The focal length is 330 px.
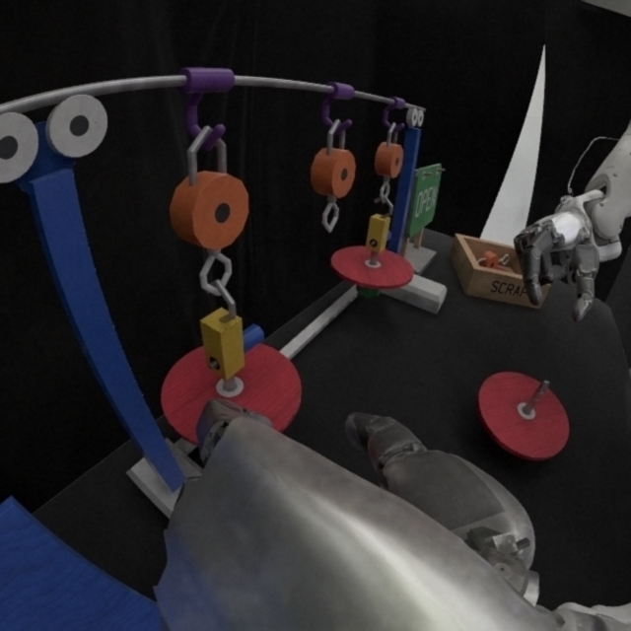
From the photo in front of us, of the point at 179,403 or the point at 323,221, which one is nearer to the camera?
the point at 179,403

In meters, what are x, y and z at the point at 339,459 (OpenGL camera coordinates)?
(0.024, -0.146, -0.308)

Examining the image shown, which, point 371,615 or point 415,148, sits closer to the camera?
point 371,615

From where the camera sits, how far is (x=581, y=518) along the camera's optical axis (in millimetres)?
228

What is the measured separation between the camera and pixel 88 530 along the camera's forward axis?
20.7 centimetres

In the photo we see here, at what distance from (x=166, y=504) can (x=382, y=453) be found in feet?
0.678

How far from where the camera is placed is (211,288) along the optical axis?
0.205 metres

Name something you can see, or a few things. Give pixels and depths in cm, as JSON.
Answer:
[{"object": "yellow block", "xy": [229, 326], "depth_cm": 22.3}, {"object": "orange cylinder", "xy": [221, 217], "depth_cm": 17.7}, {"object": "pin", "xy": [248, 334], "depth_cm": 26.2}, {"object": "red disc", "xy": [525, 430], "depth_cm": 28.0}]

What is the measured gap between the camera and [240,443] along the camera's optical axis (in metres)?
0.070

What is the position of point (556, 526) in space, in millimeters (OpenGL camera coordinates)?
(255, -223, -227)

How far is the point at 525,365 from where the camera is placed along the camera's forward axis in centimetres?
43.1

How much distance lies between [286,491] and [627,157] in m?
0.591

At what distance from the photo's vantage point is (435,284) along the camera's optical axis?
1.774 ft

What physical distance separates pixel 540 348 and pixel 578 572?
371mm

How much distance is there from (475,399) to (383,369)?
0.427ft

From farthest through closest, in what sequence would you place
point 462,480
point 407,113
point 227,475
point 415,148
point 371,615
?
1. point 415,148
2. point 407,113
3. point 462,480
4. point 227,475
5. point 371,615

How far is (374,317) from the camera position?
50.6cm

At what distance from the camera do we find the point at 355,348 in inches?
17.56
